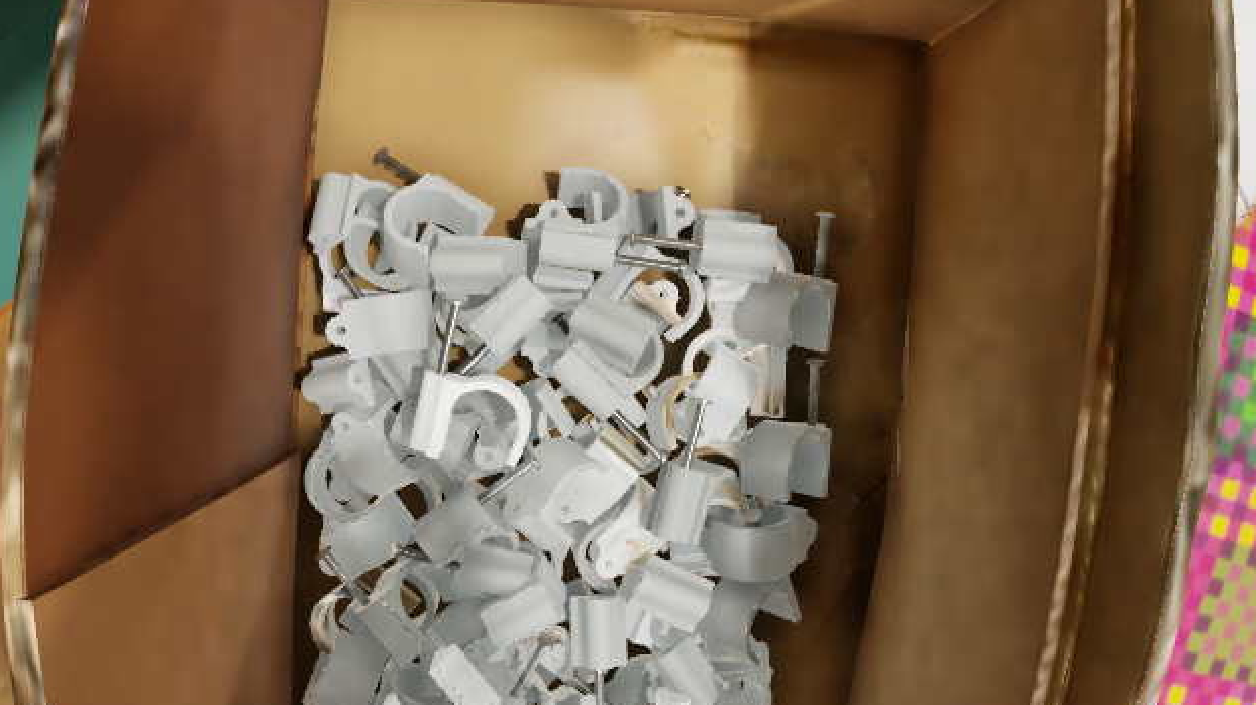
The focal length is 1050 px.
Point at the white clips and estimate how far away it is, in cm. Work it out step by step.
Pixel: (693, 651)
Endpoints: (323, 522), (813, 542)
Apparent size = √((813 − 323)² + (542 − 522)²) = 490 px
Real size ≈ 11.2 cm
Depth = focal length × real size / apparent size = 1050 × 11.2 / 490 = 24.0 cm
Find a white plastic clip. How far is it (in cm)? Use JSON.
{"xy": [455, 677], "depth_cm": 20.8}
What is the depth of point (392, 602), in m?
0.217
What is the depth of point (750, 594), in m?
0.220
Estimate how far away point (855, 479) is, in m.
0.241
